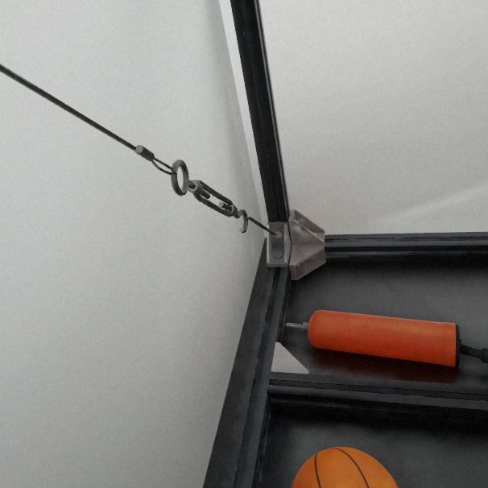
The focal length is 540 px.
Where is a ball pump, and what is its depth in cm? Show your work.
Position in the image: (376, 328)
Opposite edges: (412, 360), (416, 319)
Size in the image = √((416 − 412)² + (360 − 319)²) = 41 px
Real size ≈ 3.1 cm
Distance = focal length × real size / size in the image = 540 × 3.1 / 41 = 40.8 cm
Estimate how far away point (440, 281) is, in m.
0.480
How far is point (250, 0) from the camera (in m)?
0.409
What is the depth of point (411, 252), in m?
0.508
